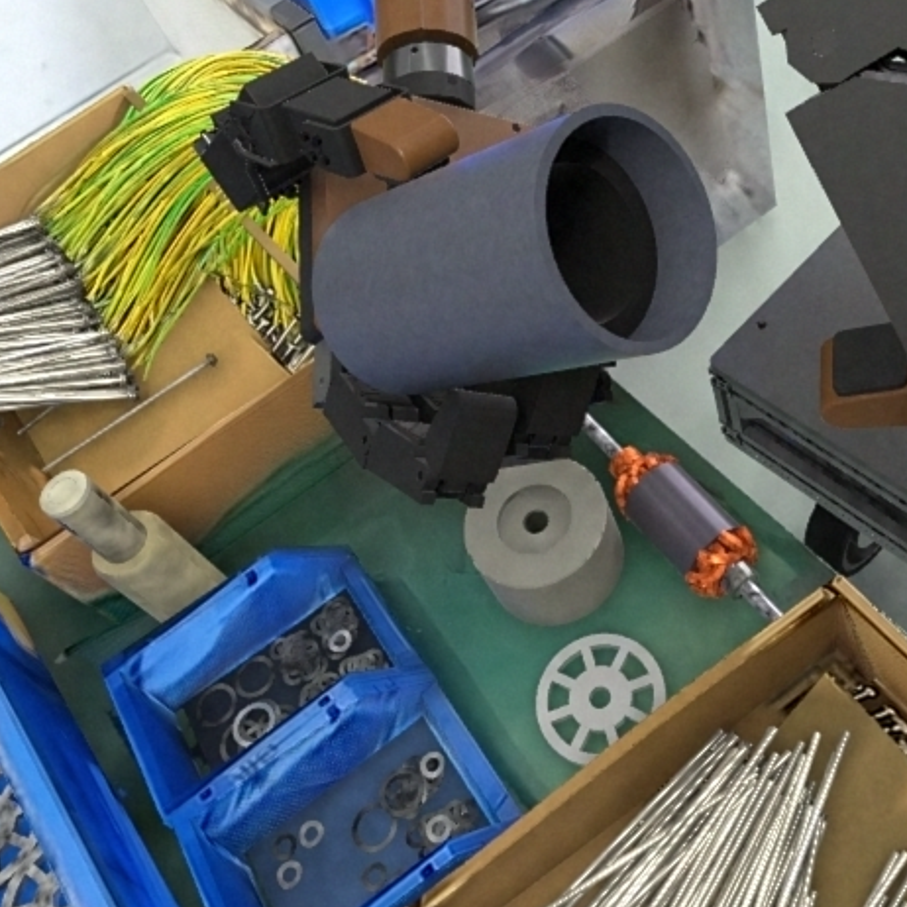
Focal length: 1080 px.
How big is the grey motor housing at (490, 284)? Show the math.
True size ≈ 13.7 cm
Endpoints: (331, 351), (706, 195)
Size in the image = √((706 − 331)² + (351 − 195)²) = 406 px
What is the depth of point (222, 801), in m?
0.550
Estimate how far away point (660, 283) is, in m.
0.343
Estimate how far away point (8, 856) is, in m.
0.622
